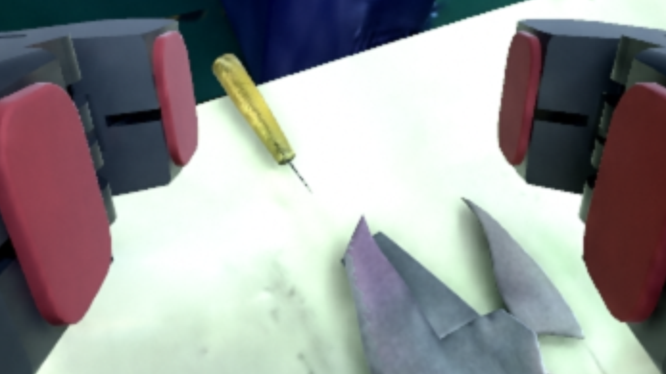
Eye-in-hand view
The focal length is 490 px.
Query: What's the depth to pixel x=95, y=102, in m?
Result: Roughly 0.122 m.
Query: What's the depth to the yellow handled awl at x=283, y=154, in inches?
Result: That's 12.0 in.
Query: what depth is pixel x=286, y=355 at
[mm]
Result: About 253 mm from the camera.
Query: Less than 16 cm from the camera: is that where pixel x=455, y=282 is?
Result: No
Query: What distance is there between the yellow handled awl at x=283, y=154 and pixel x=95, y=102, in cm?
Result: 18.4 cm
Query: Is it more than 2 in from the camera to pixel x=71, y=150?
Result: Yes
